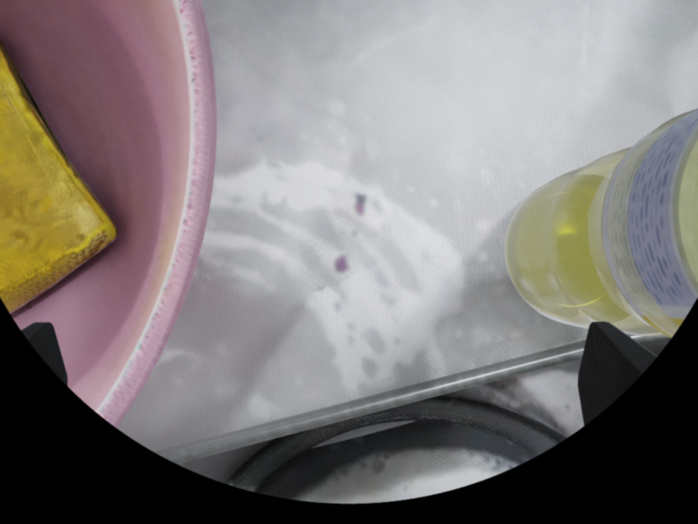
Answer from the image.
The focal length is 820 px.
> Tell me the sideways offset of the surface at (594,143) relative to the end effector.
A) left by 4.5 inches
B) right by 4.5 inches
B
> Should you shift left or right to be lined up with the surface at (544,121)?
A) left
B) right
B
> Is the surface at (344,189) at a distance of less than 20 inches from the tips of the gripper fingers?
A) No
B) Yes
B
> Distance, please: fingertips to the steel sink near (326,417).
A) 3.0 inches
B) 8.7 inches
C) 5.1 inches
B
